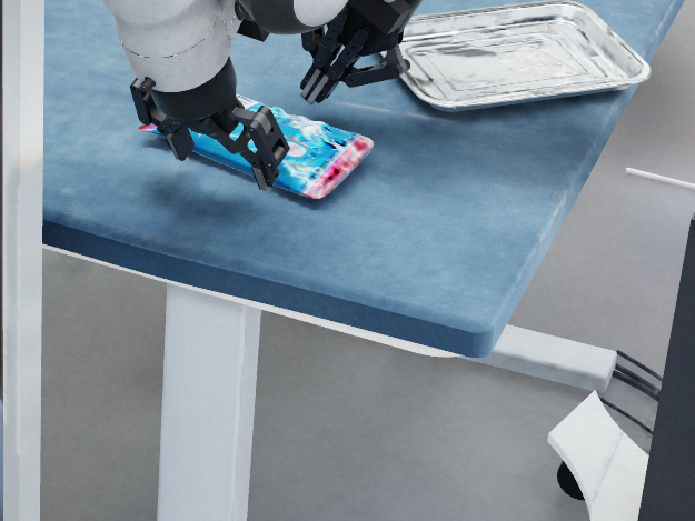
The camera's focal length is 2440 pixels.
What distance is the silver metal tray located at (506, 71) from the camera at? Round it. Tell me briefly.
The camera is 8 ft from the silver metal tray located at (506, 71).
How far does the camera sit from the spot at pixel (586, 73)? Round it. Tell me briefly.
Its depth is about 8 ft.
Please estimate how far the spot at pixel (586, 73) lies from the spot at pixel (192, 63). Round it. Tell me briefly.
~2 ft
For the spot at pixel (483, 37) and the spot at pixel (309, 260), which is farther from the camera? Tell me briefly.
I think the spot at pixel (483, 37).
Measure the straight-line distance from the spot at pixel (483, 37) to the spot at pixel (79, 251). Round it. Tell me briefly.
I'd say 2 ft.
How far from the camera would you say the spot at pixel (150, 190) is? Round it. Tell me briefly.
It's about 7 ft away.
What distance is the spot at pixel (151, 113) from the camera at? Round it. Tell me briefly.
7 ft or so.
